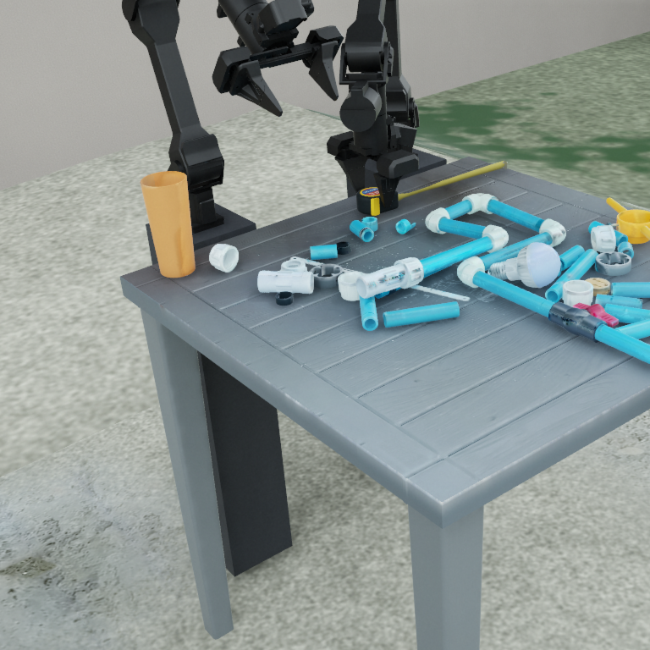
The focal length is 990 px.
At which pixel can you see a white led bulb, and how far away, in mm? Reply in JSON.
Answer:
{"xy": [542, 257], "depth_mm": 1367}

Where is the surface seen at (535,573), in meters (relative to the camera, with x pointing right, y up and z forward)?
(0.407, -0.481, 1.920)

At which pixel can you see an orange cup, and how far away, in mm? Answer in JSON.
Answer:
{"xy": [171, 206], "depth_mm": 1462}

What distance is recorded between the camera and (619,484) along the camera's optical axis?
6.919 ft

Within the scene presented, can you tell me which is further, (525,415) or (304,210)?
(304,210)

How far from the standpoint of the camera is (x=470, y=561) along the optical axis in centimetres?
110.1

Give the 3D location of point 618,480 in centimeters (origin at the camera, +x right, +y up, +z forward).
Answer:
(62.7, -33.2, 212.1)

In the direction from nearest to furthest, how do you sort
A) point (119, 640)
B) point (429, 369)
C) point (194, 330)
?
point (429, 369)
point (194, 330)
point (119, 640)

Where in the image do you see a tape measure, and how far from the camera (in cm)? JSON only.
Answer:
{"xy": [370, 199], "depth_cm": 167.1}

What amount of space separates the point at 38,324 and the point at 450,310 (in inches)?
79.01

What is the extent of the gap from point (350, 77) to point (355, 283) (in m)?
0.373

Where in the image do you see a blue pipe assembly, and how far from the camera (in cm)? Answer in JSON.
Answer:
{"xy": [551, 235], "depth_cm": 150.4}

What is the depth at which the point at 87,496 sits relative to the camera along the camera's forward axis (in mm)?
2277

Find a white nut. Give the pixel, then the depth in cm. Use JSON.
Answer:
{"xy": [227, 255], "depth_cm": 154.3}

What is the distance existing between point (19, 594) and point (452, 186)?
3.904 feet

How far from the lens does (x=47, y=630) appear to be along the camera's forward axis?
1.927 meters

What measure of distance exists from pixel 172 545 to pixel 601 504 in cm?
90.5

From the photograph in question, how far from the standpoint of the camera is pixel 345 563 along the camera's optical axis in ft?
6.567

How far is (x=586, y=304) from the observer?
133.1 centimetres

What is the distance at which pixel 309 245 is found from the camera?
159.4cm

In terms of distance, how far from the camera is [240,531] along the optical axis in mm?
1936
